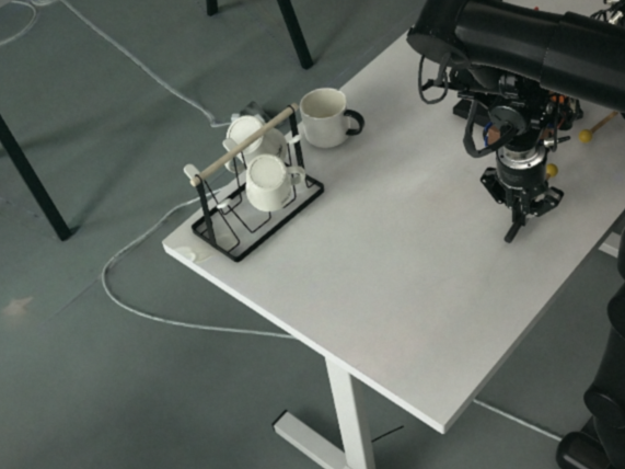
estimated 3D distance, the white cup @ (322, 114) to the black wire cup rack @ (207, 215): 1.2 ft.
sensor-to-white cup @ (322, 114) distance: 5.7 ft.
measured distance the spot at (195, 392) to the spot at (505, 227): 3.5 ft.
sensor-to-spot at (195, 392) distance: 7.4 ft.
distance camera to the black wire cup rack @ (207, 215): 4.9 ft.
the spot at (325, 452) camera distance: 6.7 ft.
